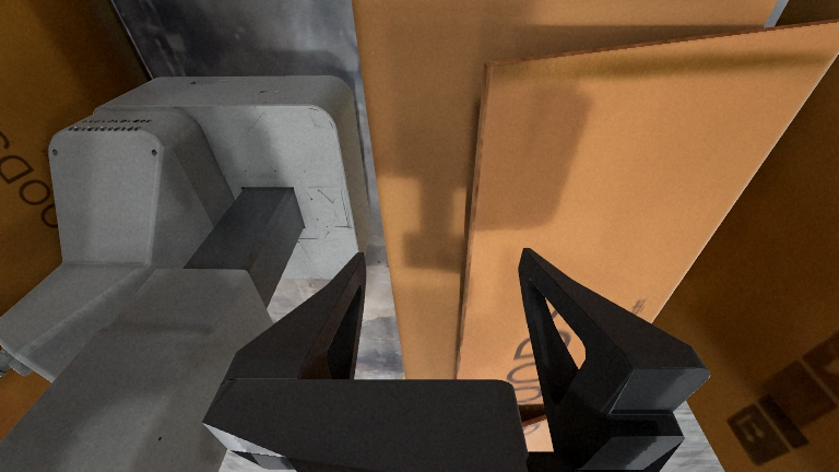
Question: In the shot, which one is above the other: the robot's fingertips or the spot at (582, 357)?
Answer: the robot's fingertips

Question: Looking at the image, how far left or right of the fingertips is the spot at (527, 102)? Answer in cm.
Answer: right: 3.3

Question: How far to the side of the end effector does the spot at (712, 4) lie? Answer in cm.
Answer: right: 10.4

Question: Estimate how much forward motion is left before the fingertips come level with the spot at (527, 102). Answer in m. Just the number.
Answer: 0.027

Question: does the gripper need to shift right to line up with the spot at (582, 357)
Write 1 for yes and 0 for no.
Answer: 1

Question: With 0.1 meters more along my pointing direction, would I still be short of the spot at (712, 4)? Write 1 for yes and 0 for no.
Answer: 0

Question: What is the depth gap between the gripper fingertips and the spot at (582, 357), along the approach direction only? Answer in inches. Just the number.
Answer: 1.8

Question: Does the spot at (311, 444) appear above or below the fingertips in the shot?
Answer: below

